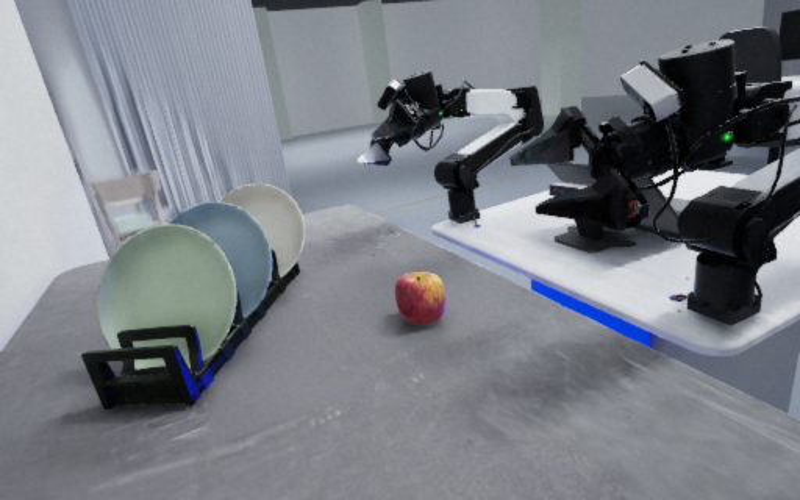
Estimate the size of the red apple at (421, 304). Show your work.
Real size ≈ 7.6 cm
Edge pixels: (421, 271), (421, 324)
Size in pixels = 324 - 271 = 53 px
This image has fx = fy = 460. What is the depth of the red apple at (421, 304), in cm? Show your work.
Depth = focal length * real size / size in pixels = 460 * 7.6 / 53 = 66.0 cm
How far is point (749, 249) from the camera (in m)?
0.492
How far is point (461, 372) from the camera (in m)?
0.527
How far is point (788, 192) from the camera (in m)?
0.517
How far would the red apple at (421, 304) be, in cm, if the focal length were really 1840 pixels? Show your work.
Depth = focal length * real size / size in pixels = 1840 * 7.6 / 53 = 263.8 cm
